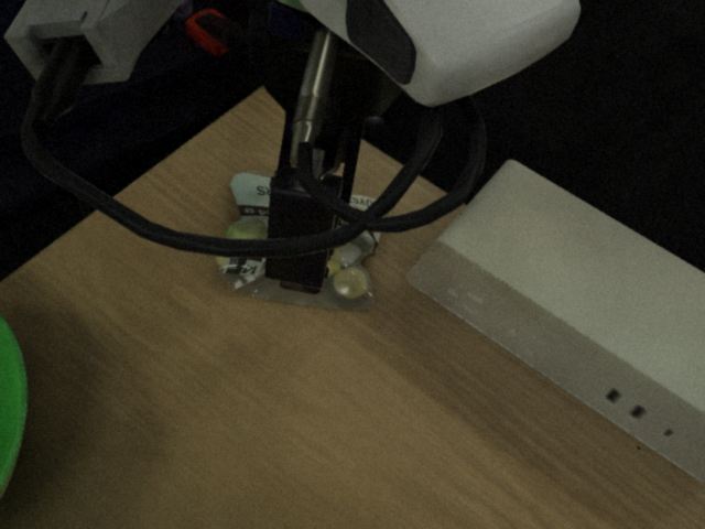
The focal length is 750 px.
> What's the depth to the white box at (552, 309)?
Around 0.369m.
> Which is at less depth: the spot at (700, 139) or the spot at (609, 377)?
It looks like the spot at (609, 377) is nearer.
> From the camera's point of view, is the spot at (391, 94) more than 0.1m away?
yes
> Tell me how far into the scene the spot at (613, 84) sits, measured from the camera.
Maybe 1.682m.
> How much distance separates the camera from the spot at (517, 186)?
Roughly 0.410m from the viewpoint.
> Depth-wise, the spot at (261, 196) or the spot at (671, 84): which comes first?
Should be the spot at (261, 196).
